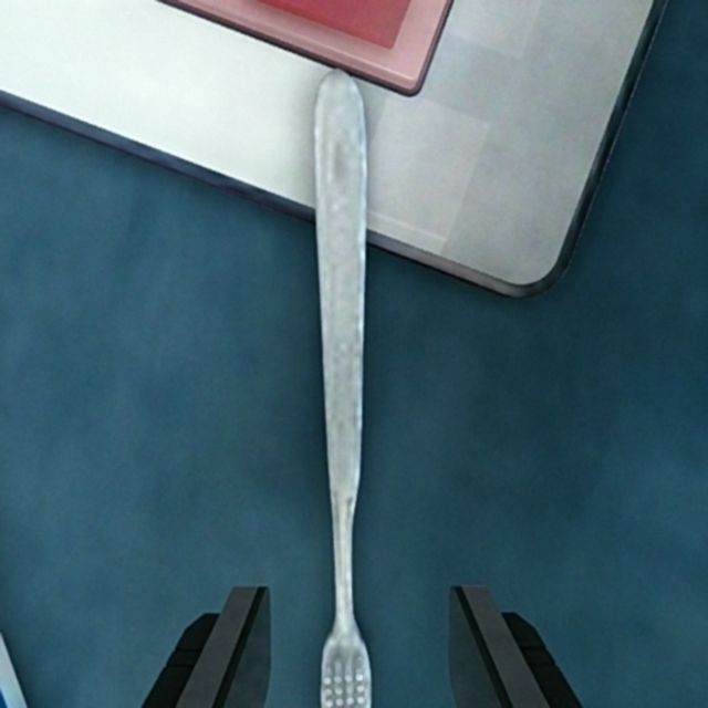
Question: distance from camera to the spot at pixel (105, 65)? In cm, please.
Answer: 14.5 centimeters

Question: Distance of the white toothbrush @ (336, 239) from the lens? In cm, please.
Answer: 14.1 centimeters

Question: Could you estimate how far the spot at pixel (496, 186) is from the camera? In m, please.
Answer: 0.147 meters

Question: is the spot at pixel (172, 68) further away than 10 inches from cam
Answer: No

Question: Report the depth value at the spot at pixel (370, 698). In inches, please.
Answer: 6.0 inches

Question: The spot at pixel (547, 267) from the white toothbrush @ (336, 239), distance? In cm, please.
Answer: 6.1 centimeters

